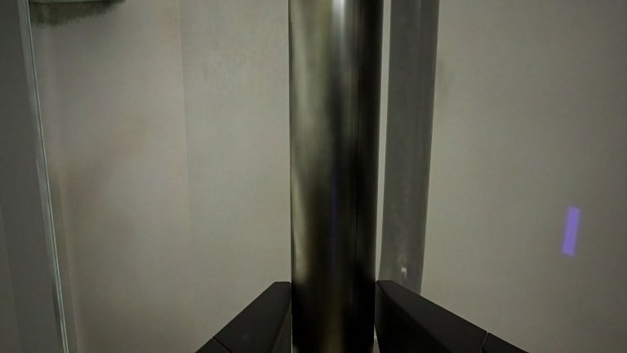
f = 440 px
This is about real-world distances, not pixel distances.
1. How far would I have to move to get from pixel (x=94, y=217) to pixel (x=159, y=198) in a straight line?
190 mm or so.
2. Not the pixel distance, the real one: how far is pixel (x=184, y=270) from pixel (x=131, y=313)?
About 201 mm apart.
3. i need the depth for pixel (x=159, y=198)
The depth is 987 mm.
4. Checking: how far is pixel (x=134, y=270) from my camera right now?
Close to 1044 mm.
